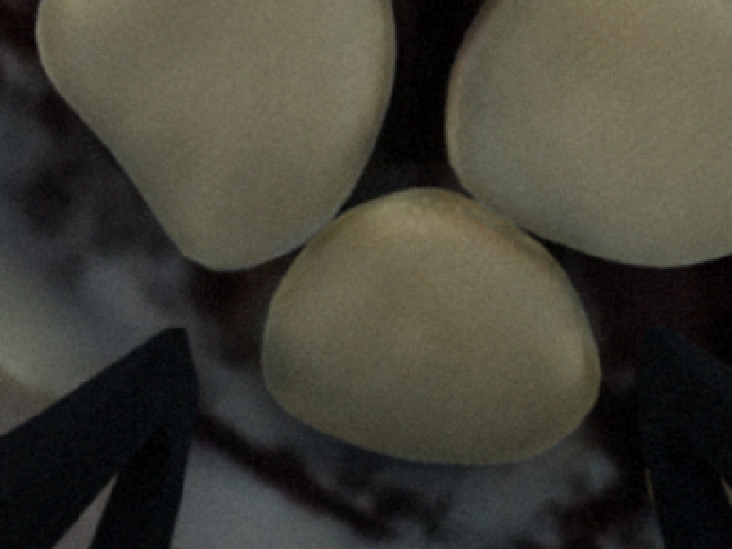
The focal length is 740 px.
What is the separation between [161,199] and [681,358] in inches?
2.94

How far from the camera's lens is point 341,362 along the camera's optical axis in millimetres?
117

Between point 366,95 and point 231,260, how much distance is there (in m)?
0.03

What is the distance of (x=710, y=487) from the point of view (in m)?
0.10

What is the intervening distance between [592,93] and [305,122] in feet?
0.13

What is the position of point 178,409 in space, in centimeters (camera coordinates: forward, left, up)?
(11.2, 2.8, -2.0)

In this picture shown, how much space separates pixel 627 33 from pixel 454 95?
0.03 m

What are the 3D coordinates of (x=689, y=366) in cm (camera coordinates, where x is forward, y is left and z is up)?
(9.4, -4.1, -1.2)

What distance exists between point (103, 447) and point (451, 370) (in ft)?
0.17

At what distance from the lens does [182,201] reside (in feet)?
0.35

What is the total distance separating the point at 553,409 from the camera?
0.12 m

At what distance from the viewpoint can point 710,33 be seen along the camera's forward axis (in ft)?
0.31

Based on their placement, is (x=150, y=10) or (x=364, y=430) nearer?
(x=150, y=10)

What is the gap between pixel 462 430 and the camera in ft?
0.39

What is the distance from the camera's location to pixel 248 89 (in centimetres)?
10.1

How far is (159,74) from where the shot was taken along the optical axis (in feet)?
0.33

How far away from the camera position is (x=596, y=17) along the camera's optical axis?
0.315 feet

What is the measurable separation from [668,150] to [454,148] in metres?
0.03

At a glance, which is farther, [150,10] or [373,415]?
[373,415]

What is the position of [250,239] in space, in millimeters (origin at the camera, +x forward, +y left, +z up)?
(108, 17, 5)
